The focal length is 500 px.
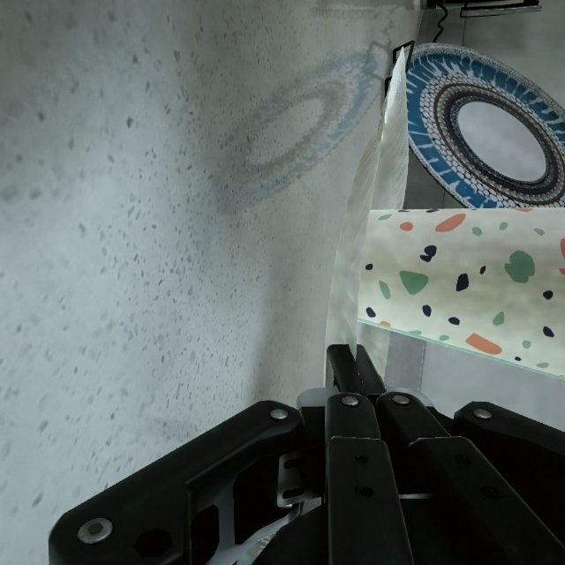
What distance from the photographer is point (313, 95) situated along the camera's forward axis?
375 mm

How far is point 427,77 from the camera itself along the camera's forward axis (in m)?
0.830

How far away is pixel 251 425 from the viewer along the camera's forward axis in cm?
11.1

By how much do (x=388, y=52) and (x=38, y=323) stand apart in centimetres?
74.9

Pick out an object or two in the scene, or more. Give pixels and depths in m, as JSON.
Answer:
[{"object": "plate", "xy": [383, 184], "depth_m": 0.303}]

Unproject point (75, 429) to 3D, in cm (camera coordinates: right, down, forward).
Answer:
(-6.5, 4.6, 15.5)

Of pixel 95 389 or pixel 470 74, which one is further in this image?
pixel 470 74

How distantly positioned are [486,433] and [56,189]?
0.124 metres

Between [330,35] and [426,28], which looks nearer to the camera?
[330,35]

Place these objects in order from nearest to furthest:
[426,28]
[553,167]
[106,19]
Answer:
[106,19]
[553,167]
[426,28]

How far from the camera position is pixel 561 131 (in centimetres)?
90.3

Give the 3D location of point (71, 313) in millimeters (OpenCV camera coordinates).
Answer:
(-62, 9, 147)

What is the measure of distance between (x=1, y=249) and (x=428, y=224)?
17.9cm

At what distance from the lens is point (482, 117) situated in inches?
32.42

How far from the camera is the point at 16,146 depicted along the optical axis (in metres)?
0.121

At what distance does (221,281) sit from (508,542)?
0.192 meters

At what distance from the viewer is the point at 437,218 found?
0.237 meters

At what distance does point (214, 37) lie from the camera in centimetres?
21.1
